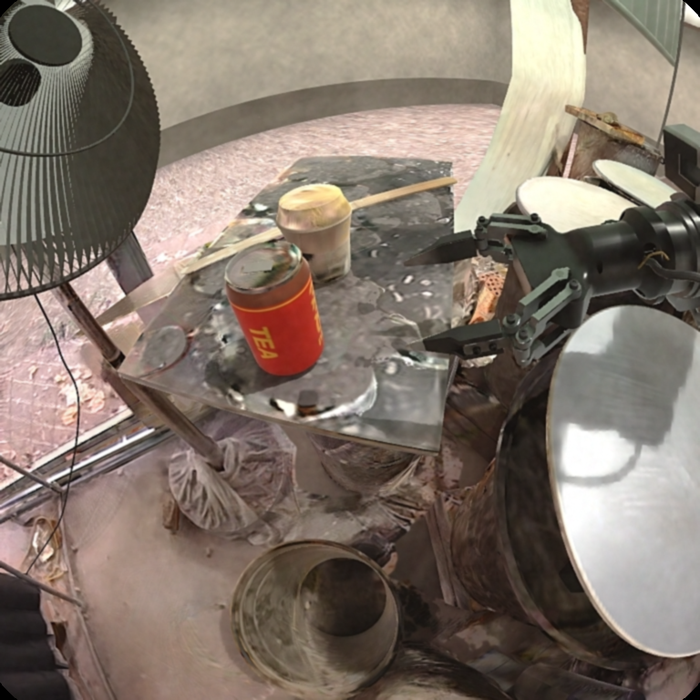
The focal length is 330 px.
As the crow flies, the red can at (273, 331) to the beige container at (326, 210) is 0.133 m.
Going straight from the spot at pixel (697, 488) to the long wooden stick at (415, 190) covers 0.555 m.
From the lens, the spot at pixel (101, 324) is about 0.734 m away.
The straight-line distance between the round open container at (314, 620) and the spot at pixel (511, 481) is 0.810 m.
